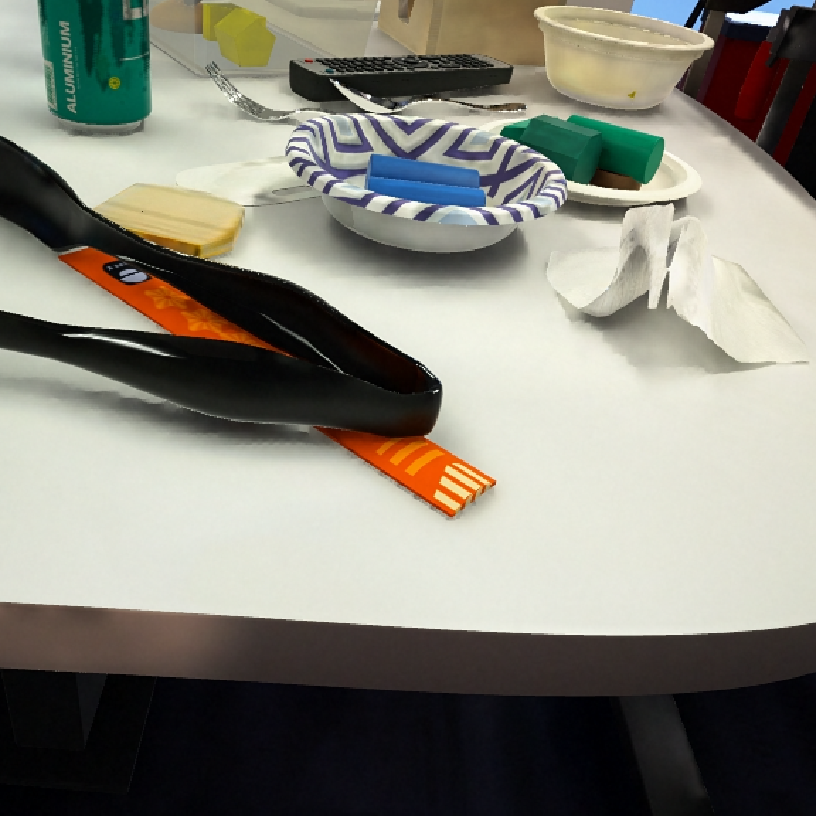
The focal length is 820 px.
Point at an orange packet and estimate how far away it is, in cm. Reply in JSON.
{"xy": [437, 475], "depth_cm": 27.2}
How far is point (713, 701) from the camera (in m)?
1.14
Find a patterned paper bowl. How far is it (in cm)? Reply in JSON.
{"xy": [337, 145], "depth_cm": 47.2}
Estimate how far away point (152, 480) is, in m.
0.26
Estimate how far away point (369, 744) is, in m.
1.03
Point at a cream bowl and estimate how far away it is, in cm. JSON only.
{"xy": [624, 61], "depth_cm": 67.8}
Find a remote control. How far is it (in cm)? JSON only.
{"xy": [384, 82], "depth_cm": 64.9}
